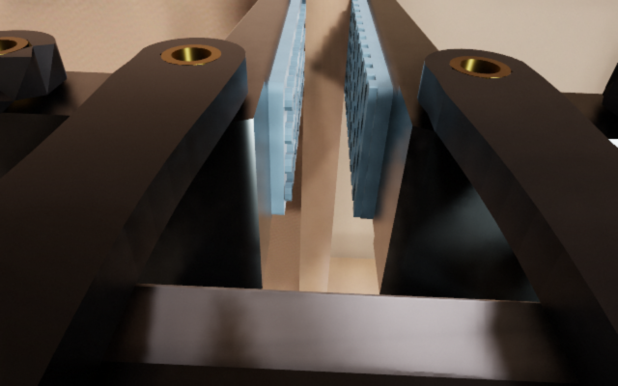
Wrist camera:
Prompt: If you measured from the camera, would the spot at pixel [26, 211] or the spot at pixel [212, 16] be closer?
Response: the spot at pixel [26, 211]

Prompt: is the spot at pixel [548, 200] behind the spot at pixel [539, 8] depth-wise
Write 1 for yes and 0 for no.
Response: 0

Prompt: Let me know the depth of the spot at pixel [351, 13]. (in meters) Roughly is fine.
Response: 0.09 m

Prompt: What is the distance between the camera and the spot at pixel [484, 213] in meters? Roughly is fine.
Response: 0.05 m

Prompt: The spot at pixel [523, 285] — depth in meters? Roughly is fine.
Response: 0.05 m

